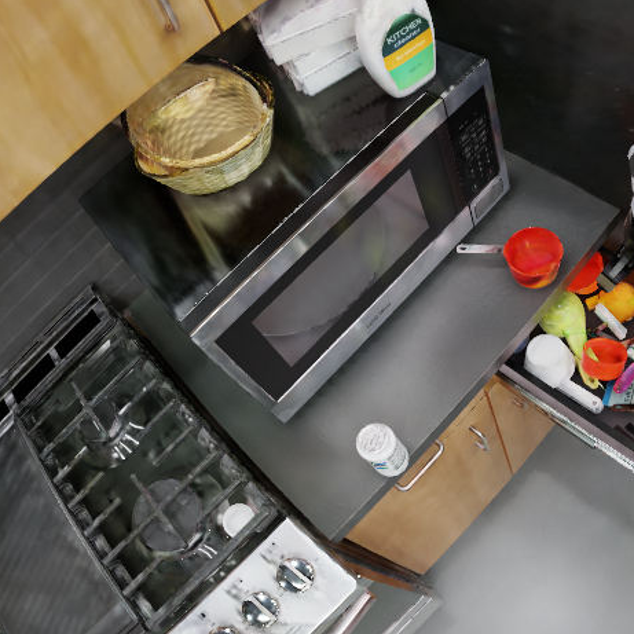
Question: I'd like the distance from the camera to the woven basket at (194, 136). Give it in centimetres. A rough figure will do. Number only.
Answer: 88

Question: what is distance of the cabinet door at (399, 531) to the camera
Give it in centimetres. A rough figure will do. Number only.
Answer: 118

Question: The spot at (633, 494) or the spot at (473, 209), farther from camera?
Answer: spot at (633, 494)

Question: Need to know the nearer one: the spot at (322, 484) or the spot at (146, 281).
Answer: spot at (146, 281)

Question: Looking at this photo, what's the depth of the spot at (145, 125) in centimetres? A rough figure will do. Number only.
Answer: 83

